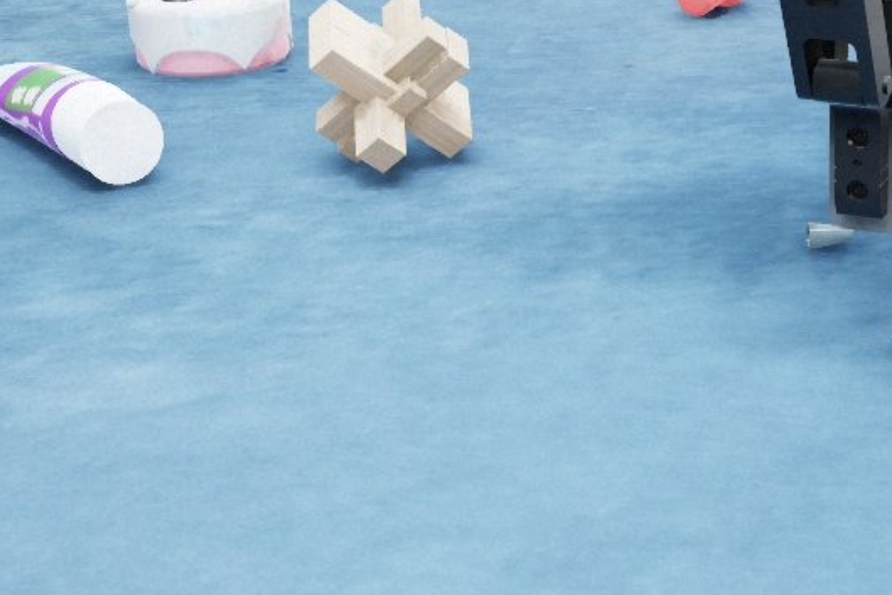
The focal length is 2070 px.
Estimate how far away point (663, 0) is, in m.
1.015
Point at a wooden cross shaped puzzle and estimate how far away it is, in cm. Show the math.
Location: (425, 88)
Opposite edges: (338, 87), (464, 73)
Apparent size = √((464 − 338)² + (87 − 73)²) = 127 px
Actual size ≈ 4.6 cm
Distance = focal length × actual size / apparent size = 2070 × 4.6 / 127 = 75.0 cm
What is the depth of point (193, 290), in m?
0.665
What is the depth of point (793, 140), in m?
0.799
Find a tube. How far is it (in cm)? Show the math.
Location: (7, 93)
Opposite edges: (6, 121), (41, 62)
Apparent size = √((41 − 6)² + (121 − 62)²) = 69 px
Actual size ≈ 2.7 cm
Distance = focal length × actual size / apparent size = 2070 × 2.7 / 69 = 81.0 cm
